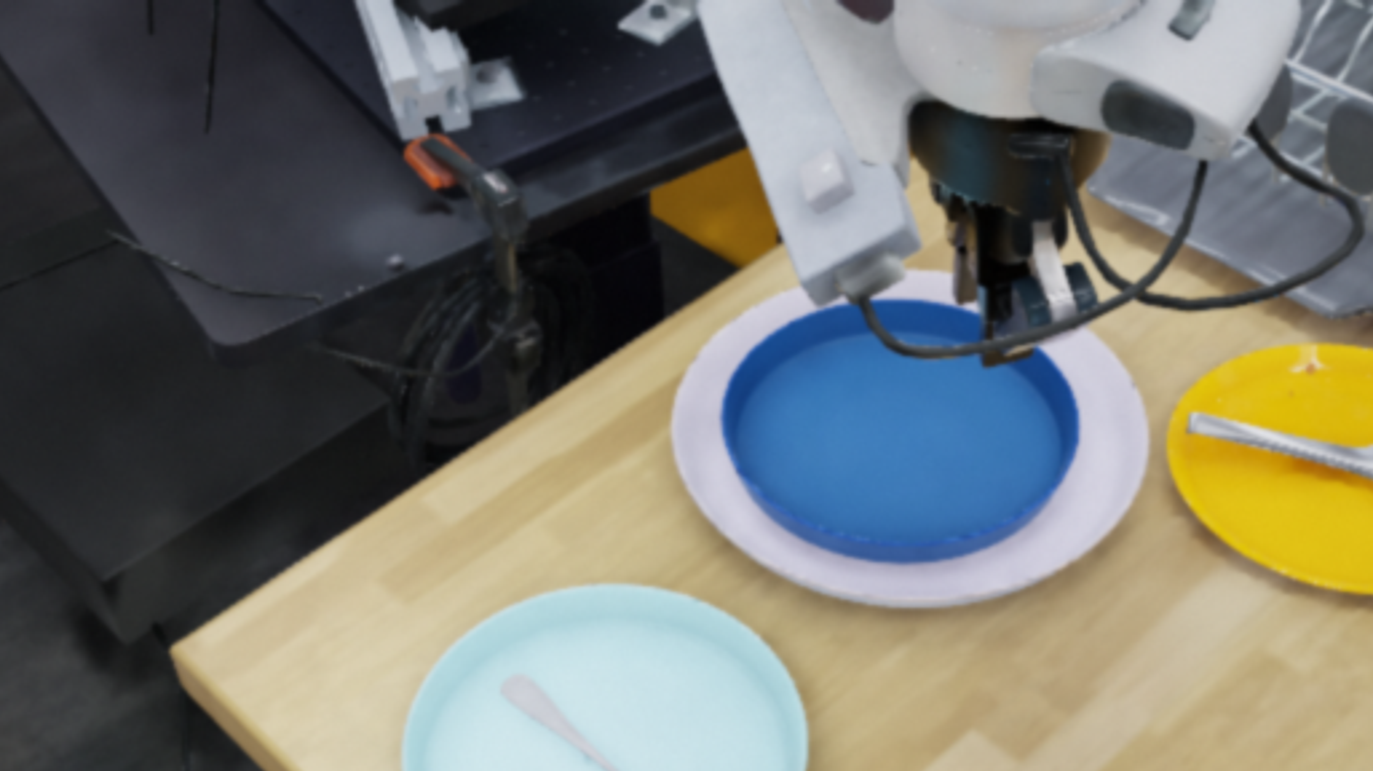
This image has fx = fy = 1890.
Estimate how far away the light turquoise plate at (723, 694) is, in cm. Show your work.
Actual size ≈ 18.6 cm
Edge pixels: (401, 757), (807, 757)
Size in the image = 807 - 401 = 406 px
Distance = focal length * actual size / size in the image = 1890 * 18.6 / 406 = 86.6 cm
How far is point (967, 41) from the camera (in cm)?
61.2
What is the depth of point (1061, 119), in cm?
62.7
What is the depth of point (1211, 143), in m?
0.606
